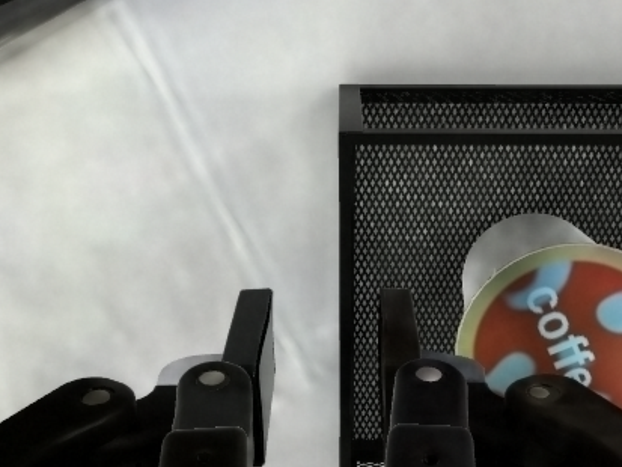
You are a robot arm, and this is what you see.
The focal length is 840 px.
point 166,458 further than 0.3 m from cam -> no
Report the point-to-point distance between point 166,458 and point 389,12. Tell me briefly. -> The straight-line distance between point 166,458 and point 389,12 is 0.134 m.
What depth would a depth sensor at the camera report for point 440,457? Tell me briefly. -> Point 440,457 appears at a camera distance of 0.113 m.
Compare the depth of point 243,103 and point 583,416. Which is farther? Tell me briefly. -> Looking at point 243,103 and point 583,416, the one further back is point 243,103.
